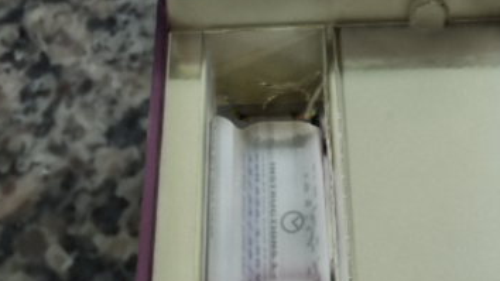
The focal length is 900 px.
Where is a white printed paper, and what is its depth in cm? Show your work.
Position in the image: (242, 260)
Edges: (206, 213), (326, 213)
Size in the image = 326 - 206 = 120 px
True size ≈ 3.5 cm
Depth = focal length * true size / size in the image = 900 * 3.5 / 120 = 26.2 cm
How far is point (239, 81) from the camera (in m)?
0.291
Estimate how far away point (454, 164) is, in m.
0.242
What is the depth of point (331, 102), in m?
0.254
